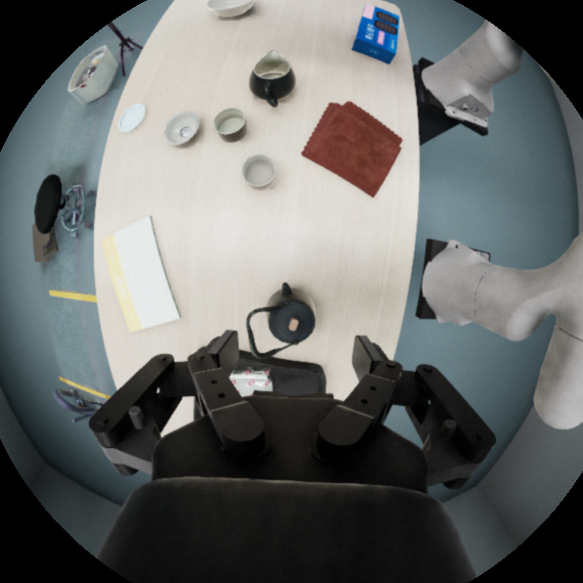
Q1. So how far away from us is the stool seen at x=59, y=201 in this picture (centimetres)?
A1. It's roughly 63.3 centimetres from the lens.

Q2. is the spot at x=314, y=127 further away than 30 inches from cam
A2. No.

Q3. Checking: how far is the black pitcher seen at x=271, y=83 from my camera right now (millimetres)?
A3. Approximately 279 millimetres.

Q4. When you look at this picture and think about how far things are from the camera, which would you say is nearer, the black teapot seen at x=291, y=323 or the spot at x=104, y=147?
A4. The black teapot seen at x=291, y=323 is closer.

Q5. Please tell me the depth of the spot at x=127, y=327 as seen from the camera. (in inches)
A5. Estimated at 16.7 inches.

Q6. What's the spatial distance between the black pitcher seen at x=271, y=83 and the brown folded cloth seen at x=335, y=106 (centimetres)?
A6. It's about 13.7 centimetres.

